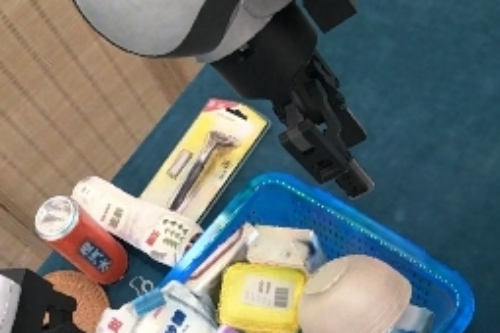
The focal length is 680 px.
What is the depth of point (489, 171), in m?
0.757
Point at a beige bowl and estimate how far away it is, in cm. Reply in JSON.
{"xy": [334, 316], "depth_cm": 61.5}
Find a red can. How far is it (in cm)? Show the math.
Position in the image: (67, 214)
Endpoints: (65, 258), (99, 224)
Span in the image = √((99 - 65)² + (258 - 224)²) = 48 px
Real span ≈ 5.6 cm
Depth = focal length · real span / span in the image = 680 · 5.6 / 48 = 79.3 cm
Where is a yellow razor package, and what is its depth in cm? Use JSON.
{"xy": [189, 196], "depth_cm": 85.8}
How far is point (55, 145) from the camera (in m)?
1.556
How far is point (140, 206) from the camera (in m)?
0.834
